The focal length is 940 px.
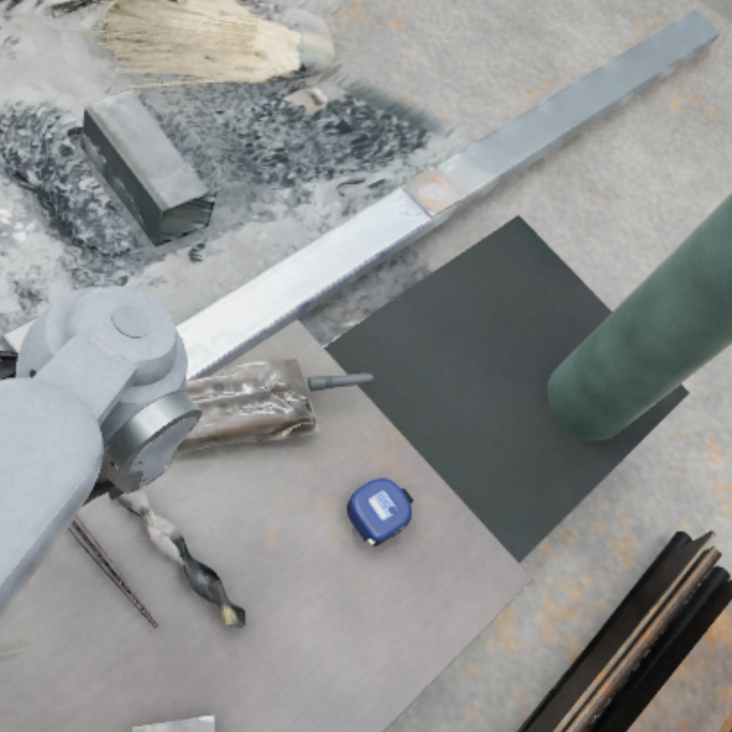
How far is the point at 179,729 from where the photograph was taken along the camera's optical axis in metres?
0.809

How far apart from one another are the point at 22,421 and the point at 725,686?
97.5 centimetres

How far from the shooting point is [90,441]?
0.466 metres

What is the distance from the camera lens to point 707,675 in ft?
3.696

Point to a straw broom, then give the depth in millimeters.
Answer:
(256, 49), 1530 millimeters

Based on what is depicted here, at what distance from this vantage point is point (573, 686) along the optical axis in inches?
44.27

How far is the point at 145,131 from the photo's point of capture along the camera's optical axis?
4.331 feet

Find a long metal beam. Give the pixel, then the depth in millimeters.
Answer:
(310, 276), 1329 millimeters

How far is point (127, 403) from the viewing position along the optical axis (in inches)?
20.45

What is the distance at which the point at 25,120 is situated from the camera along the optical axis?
4.442 feet

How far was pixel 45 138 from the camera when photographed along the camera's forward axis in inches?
52.61

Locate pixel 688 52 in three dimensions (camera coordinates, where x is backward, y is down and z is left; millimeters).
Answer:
(-1833, -609, -627)

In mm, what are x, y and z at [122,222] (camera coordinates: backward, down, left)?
(-1321, -199, 338)

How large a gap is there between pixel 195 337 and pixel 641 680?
72.7 cm

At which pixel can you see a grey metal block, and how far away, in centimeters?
[127,119], 132.2 centimeters

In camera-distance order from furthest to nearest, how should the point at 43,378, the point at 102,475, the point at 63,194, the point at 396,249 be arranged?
1. the point at 396,249
2. the point at 63,194
3. the point at 102,475
4. the point at 43,378

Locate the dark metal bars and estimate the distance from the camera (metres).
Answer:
(688, 614), 1.259 metres

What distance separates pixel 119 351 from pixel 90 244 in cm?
83.9

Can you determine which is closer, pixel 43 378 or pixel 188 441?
pixel 43 378

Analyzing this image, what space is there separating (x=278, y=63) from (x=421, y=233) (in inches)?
14.70

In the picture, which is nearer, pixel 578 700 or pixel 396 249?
pixel 578 700
